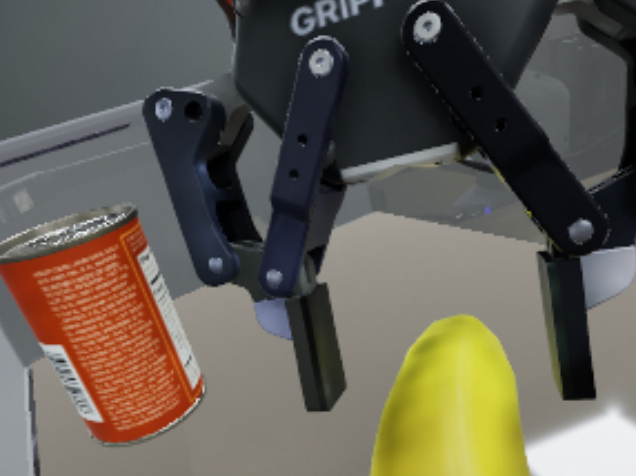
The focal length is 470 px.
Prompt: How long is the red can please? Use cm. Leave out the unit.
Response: 10.0

